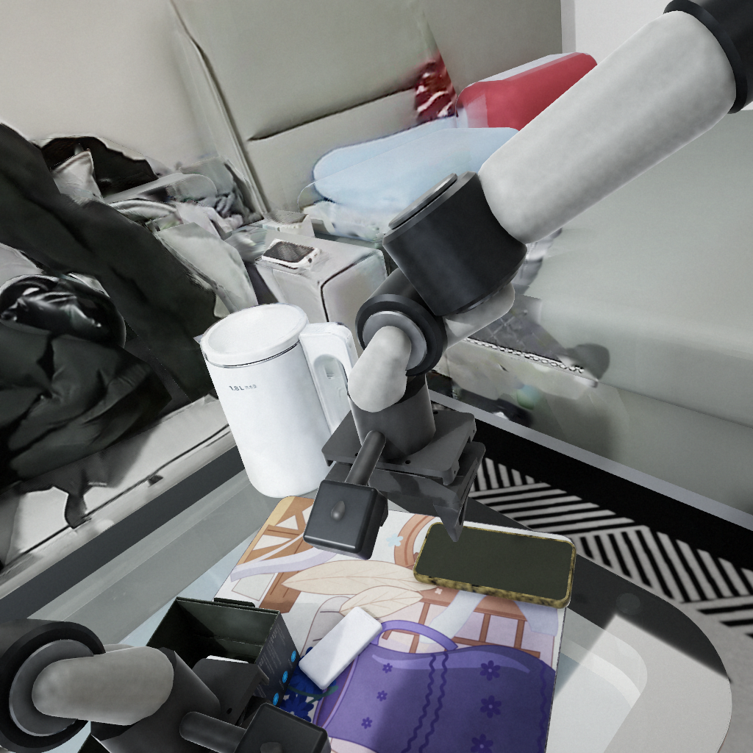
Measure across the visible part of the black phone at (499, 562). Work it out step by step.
Actual size ≈ 16.1 cm
Edges: (420, 549), (573, 576)
Size in pixels = √((573 − 420)² + (576 − 549)²) = 155 px
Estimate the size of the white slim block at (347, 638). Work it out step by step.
Actual size ≈ 8.2 cm
Edges: (309, 677), (371, 616)
Size in pixels = √((371 − 309)² + (677 − 616)²) = 87 px
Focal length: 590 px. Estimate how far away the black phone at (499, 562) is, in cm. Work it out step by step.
Depth = focal length × actual size / size in pixels = 590 × 16.1 / 155 = 61.3 cm
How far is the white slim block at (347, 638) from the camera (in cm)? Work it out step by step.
Depth = focal length × actual size / size in pixels = 590 × 8.2 / 87 = 55.6 cm
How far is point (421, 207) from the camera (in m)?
0.306
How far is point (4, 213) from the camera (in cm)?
110.2
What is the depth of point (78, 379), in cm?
106.1
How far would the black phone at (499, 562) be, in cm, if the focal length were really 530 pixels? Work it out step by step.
Depth = focal length × actual size / size in pixels = 530 × 16.1 / 155 = 55.1 cm
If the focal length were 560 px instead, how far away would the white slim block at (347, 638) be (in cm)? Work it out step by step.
Depth = focal length × actual size / size in pixels = 560 × 8.2 / 87 = 52.8 cm
